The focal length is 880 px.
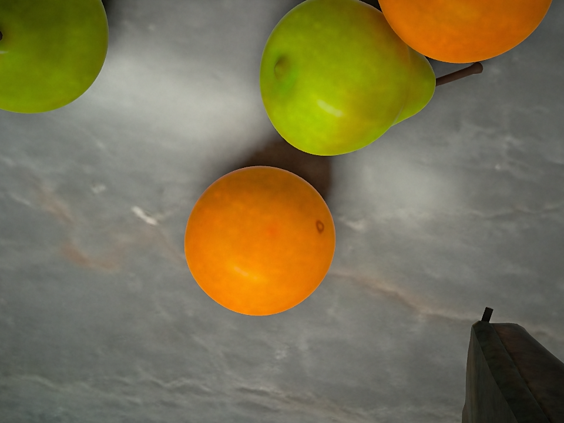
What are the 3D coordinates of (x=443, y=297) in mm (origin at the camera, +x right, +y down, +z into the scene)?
(40, 21, 219)

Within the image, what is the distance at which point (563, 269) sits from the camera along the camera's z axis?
0.700 ft

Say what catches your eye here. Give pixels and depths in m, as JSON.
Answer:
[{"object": "orange fake fruit", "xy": [242, 244], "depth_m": 0.177}]

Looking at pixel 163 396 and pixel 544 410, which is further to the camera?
pixel 163 396

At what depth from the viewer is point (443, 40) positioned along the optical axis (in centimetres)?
15.4

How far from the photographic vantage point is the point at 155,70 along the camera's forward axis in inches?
7.50

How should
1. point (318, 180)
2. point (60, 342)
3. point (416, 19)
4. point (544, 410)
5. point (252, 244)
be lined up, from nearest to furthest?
point (544, 410) → point (416, 19) → point (252, 244) → point (318, 180) → point (60, 342)

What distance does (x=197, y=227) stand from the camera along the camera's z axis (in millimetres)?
183

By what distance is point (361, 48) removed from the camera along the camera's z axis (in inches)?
6.21

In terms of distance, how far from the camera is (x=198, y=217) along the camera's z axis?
0.604ft

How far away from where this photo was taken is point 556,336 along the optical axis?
0.734ft

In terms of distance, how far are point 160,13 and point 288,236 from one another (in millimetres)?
54

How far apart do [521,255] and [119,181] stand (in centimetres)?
9.7

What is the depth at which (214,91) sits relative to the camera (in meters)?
0.192

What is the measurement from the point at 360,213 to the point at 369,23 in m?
0.058

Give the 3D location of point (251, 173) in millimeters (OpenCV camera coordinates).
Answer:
(-6, -8, 185)

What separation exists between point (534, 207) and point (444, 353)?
4.7 centimetres

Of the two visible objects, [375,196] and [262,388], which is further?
[262,388]
